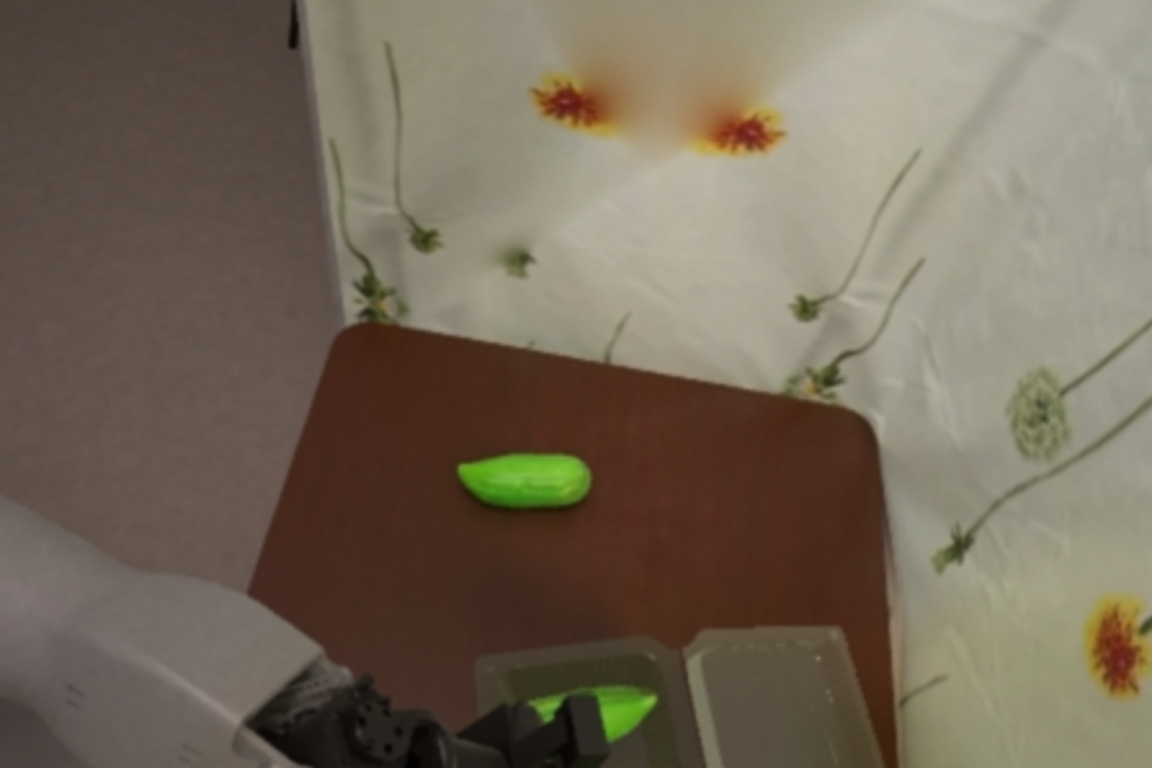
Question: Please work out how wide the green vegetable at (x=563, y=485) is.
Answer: ~4.9 cm

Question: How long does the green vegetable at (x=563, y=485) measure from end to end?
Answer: ~12.2 cm

